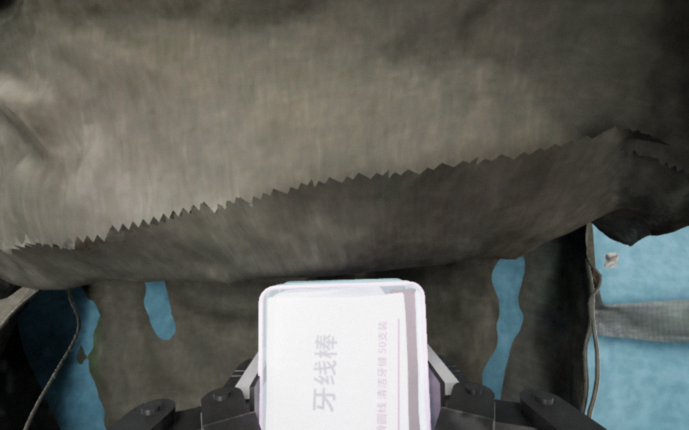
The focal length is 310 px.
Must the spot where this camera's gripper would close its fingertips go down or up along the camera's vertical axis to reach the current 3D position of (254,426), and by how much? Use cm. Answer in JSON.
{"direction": "up", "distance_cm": 1.9}

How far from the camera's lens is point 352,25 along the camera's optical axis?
0.307ft

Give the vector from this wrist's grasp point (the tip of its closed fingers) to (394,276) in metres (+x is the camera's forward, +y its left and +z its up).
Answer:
(0.066, -0.033, 0.028)

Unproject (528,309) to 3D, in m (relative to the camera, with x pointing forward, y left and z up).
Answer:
(0.202, -0.121, -0.062)

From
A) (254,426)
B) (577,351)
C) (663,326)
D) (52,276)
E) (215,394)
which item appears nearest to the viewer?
(254,426)

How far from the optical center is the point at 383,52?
0.094m

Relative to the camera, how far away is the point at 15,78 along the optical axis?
0.337ft

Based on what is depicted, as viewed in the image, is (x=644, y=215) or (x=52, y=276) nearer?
(x=644, y=215)

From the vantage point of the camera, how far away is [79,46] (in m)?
0.099

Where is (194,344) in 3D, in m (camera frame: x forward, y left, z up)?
(0.197, 0.096, -0.083)

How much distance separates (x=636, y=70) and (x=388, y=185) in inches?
2.68

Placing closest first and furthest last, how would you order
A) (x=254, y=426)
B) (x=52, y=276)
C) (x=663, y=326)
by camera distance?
(x=254, y=426), (x=52, y=276), (x=663, y=326)

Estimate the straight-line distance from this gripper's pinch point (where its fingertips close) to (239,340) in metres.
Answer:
0.085

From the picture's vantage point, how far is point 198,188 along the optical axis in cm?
10.4

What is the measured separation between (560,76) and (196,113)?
11.1cm

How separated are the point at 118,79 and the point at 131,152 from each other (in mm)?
24

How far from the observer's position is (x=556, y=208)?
109 mm

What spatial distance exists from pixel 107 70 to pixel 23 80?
0.102ft

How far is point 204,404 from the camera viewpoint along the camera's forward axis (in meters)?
0.091

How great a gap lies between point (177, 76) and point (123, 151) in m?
0.031

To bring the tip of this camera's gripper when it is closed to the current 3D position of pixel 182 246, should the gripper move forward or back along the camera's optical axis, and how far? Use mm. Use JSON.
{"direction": "back", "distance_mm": 19}

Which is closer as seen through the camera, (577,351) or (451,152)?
(451,152)

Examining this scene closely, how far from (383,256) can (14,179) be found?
5.14 inches

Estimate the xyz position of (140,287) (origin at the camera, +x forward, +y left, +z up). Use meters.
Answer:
(0.206, 0.136, -0.049)

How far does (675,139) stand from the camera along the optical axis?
0.079m

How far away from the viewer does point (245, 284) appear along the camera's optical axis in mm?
195

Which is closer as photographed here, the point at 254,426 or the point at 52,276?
the point at 254,426
